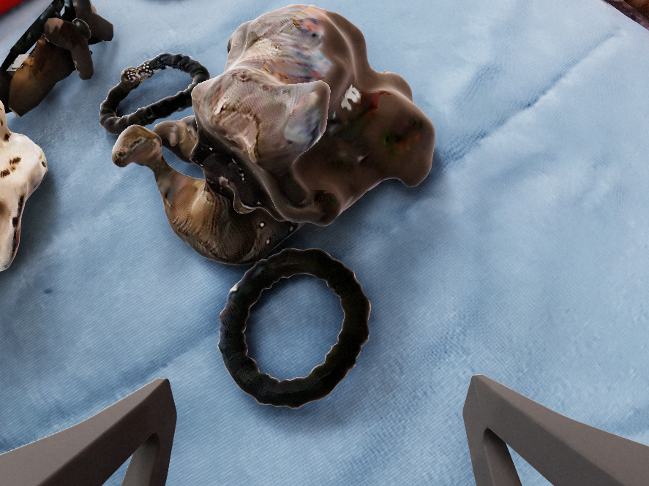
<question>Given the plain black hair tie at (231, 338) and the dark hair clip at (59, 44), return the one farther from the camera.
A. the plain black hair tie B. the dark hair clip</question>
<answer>B</answer>
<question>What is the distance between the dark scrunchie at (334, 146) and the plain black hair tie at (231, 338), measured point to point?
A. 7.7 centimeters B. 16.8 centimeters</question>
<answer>A</answer>
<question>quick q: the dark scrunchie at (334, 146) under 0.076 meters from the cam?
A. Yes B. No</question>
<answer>B</answer>
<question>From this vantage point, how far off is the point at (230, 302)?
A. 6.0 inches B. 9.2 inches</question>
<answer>A</answer>
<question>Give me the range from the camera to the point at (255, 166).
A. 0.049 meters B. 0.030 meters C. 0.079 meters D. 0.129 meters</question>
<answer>D</answer>
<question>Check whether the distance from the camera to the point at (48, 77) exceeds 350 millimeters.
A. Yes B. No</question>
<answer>B</answer>
